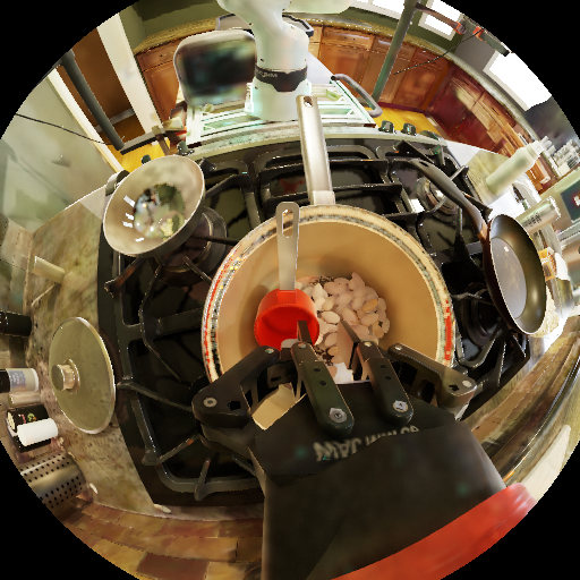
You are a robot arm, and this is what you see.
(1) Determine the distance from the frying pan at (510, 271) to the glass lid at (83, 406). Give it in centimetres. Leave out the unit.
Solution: 72.4
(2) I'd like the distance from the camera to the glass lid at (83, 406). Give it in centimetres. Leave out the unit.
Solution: 20.3
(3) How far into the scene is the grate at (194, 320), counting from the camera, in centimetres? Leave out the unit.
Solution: 24.3
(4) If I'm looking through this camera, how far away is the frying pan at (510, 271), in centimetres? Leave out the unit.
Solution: 25.5
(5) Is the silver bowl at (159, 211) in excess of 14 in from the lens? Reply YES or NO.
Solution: NO
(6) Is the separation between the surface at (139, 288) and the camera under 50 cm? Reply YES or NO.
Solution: YES
